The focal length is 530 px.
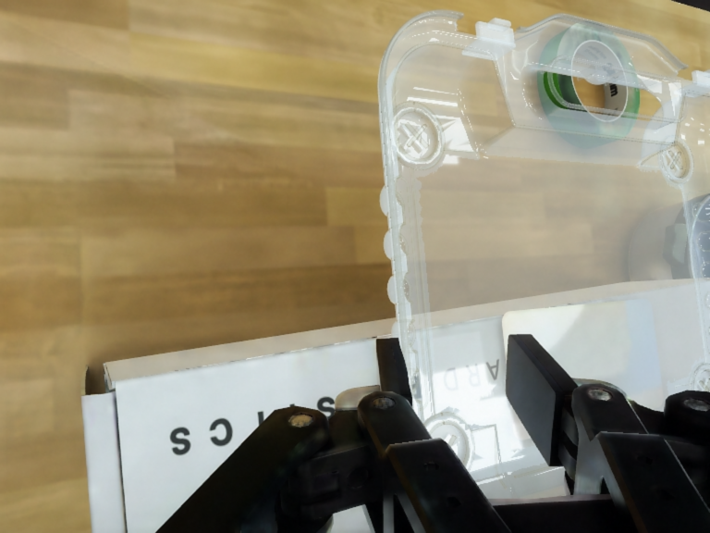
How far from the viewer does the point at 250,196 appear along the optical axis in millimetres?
337

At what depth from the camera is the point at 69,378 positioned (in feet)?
0.931

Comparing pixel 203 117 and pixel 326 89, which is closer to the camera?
pixel 203 117

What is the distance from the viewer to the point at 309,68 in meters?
0.364

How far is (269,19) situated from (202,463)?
283 mm

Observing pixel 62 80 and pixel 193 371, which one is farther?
pixel 62 80

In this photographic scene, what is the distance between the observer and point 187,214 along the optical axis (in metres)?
0.319

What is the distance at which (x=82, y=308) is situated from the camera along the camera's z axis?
28.9 cm

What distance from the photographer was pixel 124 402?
0.633 ft

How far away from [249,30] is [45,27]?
117mm

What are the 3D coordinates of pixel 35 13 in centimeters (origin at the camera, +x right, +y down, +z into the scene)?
(-17.5, -13.9, 29.1)

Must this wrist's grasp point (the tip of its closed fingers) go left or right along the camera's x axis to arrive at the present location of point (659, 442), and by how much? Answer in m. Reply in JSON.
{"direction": "right", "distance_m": 0.024}

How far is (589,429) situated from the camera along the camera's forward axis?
4.21 inches

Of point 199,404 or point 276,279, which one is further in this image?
point 276,279

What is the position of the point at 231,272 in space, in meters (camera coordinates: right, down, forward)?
(-0.076, 0.004, 0.328)

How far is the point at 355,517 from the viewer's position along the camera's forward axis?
0.756ft

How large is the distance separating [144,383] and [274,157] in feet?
0.625

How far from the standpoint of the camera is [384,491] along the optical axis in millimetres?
100

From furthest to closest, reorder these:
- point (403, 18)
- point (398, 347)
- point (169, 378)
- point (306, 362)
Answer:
point (403, 18)
point (306, 362)
point (169, 378)
point (398, 347)

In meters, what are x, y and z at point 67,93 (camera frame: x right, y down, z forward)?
(-0.160, -0.096, 0.295)

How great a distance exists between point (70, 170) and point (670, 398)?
0.977ft

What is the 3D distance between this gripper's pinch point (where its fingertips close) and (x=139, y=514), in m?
0.126

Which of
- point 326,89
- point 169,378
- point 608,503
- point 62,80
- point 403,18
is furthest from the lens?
point 403,18

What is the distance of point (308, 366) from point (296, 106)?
0.657ft

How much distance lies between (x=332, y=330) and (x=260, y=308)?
5.9 centimetres

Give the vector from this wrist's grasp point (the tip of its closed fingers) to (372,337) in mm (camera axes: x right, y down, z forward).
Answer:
(-22, 2, 77)

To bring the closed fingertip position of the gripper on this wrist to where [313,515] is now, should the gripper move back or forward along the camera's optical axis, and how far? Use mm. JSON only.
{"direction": "back", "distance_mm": 54}
